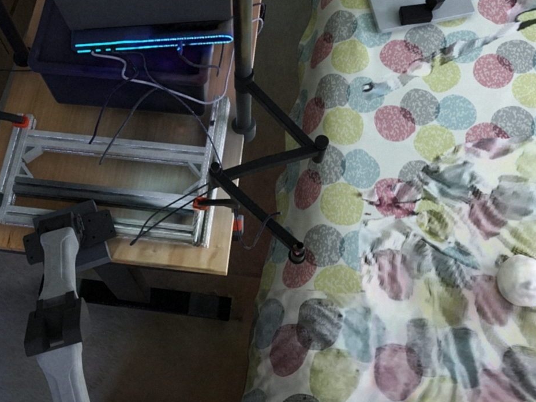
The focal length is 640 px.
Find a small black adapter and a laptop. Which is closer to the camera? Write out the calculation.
Small black adapter: pixel (431, 4), depth ≈ 192.4 cm
Laptop: pixel (194, 0), depth ≈ 131.9 cm
Depths: 131.9 < 192.4
Closer: laptop
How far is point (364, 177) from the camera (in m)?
1.793
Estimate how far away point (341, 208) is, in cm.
175.9
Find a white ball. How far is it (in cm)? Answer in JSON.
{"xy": [526, 278], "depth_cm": 154.1}
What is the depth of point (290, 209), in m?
1.911
